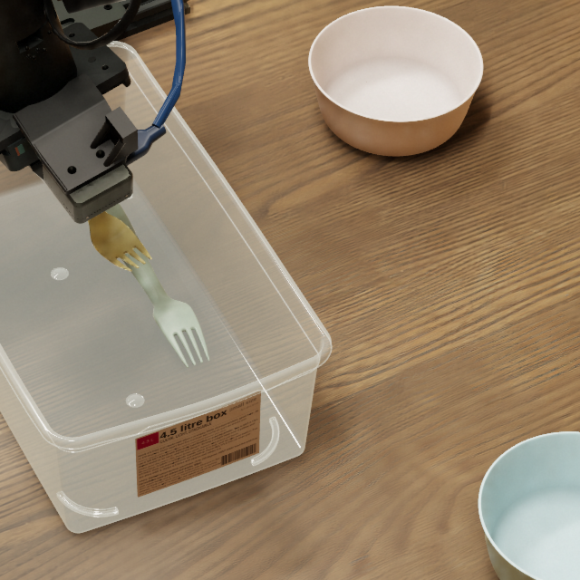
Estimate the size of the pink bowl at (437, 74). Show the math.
Actual size ≈ 11.5 cm
Opposite edges: (313, 81), (481, 81)
Apparent size = 481 − 313 = 168 px
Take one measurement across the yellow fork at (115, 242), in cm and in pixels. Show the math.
Actual size ≈ 2.5 cm
Opposite edges: (101, 254), (131, 230)
Apparent size = √((131 − 101)² + (254 − 230)²) = 38 px
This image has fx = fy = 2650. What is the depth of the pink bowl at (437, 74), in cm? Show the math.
Distance from the camera = focal length × actual size / apparent size = 2650 × 11.5 / 168 = 181.4 cm
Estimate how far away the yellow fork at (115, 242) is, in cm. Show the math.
Distance from the camera = focal length × actual size / apparent size = 2650 × 2.5 / 38 = 174.3 cm
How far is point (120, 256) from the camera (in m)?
1.640
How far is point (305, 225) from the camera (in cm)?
176.2
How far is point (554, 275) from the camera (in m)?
1.727
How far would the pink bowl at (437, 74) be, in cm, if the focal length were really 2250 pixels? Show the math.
Distance from the camera = focal length × actual size / apparent size = 2250 × 11.5 / 168 = 154.0 cm
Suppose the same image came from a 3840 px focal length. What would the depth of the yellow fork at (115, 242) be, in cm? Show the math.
Distance from the camera = focal length × actual size / apparent size = 3840 × 2.5 / 38 = 252.6 cm
